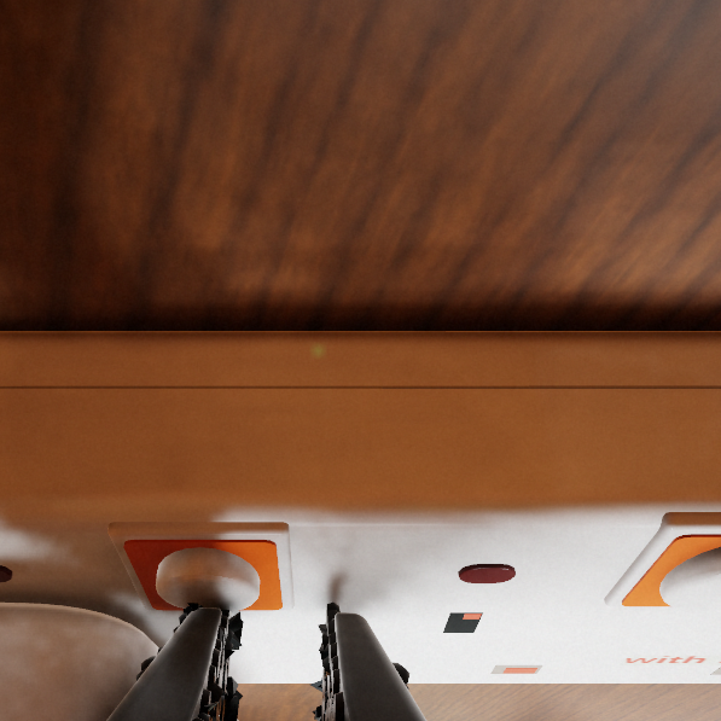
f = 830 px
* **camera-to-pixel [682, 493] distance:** 0.08 m
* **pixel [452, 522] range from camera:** 0.08 m
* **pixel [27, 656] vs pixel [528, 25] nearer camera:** pixel [528, 25]
